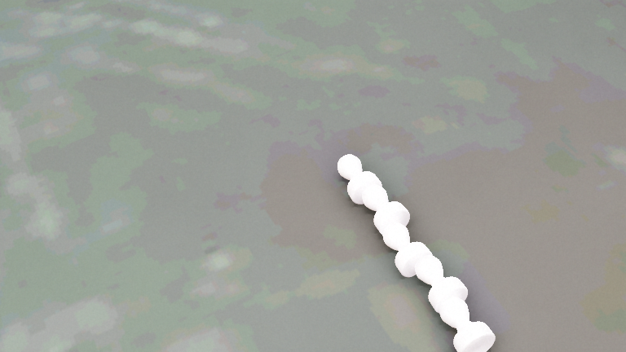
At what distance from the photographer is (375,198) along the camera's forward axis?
0.25 metres

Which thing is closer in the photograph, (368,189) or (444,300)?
(444,300)

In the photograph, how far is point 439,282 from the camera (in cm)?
22.1

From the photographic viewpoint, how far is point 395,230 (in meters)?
0.24

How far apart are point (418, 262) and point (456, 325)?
0.02 meters

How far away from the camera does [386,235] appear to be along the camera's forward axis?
0.782 ft

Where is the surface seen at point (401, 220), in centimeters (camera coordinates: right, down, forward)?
(2.7, 1.4, 24.2)

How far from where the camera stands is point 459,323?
0.707 ft

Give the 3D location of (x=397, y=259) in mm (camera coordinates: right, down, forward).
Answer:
(25, 24, 232)

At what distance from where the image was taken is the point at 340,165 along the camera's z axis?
25.8 centimetres

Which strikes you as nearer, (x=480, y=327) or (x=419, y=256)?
(x=480, y=327)

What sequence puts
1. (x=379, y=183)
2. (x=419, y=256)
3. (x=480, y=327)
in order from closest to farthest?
(x=480, y=327) < (x=419, y=256) < (x=379, y=183)

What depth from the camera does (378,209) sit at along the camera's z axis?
24.5cm

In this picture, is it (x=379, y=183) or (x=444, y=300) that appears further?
(x=379, y=183)

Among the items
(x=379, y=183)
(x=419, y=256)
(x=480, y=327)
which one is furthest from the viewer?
(x=379, y=183)

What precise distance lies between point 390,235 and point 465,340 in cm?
4.2

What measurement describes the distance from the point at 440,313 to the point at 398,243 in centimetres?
2.7

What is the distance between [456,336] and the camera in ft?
0.69

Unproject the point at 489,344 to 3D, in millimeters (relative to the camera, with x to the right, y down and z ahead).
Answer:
(47, 45, 213)

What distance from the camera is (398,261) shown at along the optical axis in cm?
23.1
